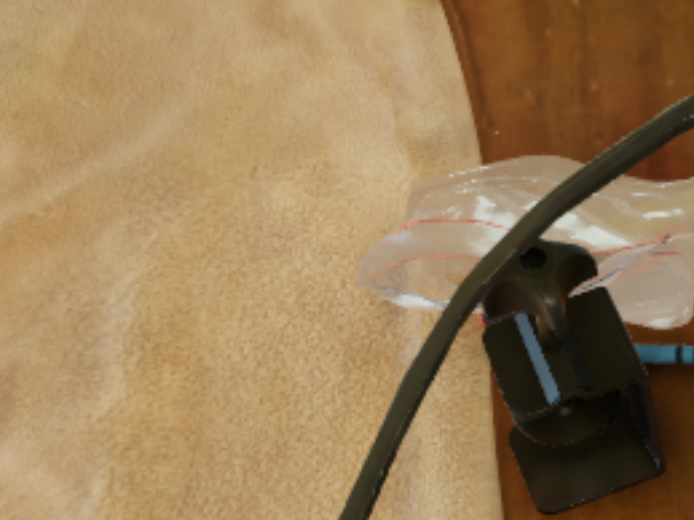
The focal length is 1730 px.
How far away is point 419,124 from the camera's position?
831 mm

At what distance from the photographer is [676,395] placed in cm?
72.0

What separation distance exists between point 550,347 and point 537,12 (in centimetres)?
28.9

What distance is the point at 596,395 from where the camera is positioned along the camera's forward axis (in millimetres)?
647

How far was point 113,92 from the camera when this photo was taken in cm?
92.4

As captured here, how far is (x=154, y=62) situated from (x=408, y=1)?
142mm

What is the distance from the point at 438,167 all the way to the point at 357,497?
0.419 m

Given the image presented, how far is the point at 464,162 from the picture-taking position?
82.7 cm

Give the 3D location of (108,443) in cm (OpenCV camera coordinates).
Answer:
(-10.3, 7.9, 75.8)

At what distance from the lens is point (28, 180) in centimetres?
89.6

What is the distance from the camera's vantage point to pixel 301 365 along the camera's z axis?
0.769 meters

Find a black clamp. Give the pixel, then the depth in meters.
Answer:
[574,352], 0.656 meters

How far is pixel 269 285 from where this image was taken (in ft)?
2.636

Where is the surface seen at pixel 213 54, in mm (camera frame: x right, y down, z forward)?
(-72, -110, 924)
